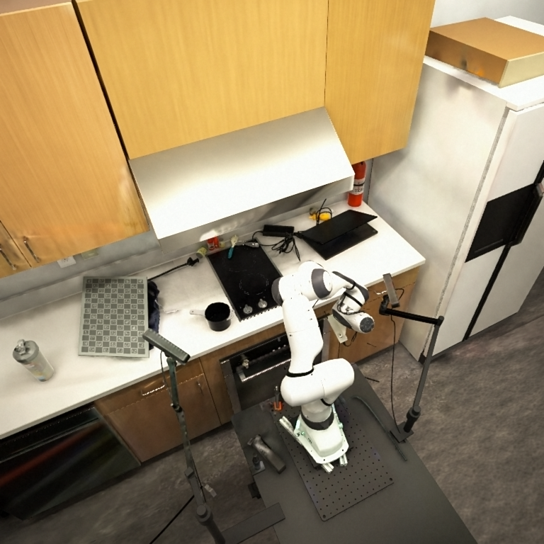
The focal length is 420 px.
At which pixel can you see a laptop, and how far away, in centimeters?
[341,232], 214.8 centimeters

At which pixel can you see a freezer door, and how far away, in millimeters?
[521,164], 1686 millimeters

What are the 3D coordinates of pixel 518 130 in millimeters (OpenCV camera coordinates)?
(902, -517, 1535)

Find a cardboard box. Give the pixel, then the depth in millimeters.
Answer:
(450, 45), 1692 millimeters

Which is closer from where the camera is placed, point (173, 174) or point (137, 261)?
point (173, 174)

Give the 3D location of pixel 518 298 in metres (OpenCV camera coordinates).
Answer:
(1.550, 0.167, 2.637)

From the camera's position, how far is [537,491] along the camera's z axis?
216.6 centimetres

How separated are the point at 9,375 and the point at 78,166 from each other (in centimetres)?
102.3

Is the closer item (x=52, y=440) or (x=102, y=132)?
(x=102, y=132)

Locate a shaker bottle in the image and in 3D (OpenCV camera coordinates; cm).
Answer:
[44,370], at (-93.2, 40.4, 171.8)

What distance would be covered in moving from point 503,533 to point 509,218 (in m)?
1.528

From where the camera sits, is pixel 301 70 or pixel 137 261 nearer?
pixel 301 70

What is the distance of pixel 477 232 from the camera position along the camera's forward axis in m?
1.868

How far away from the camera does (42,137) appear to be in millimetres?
1251

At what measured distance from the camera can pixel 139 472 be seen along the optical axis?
233.4cm

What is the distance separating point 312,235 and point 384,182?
526 mm

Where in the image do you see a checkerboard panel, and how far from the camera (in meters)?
(114,302), 1.937 meters

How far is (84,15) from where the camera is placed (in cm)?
110.4

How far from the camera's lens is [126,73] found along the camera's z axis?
4.058ft

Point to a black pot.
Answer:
(217,320)

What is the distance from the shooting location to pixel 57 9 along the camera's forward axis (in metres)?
1.072

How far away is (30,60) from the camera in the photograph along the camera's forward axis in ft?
3.666

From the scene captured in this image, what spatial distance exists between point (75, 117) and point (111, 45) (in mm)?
236
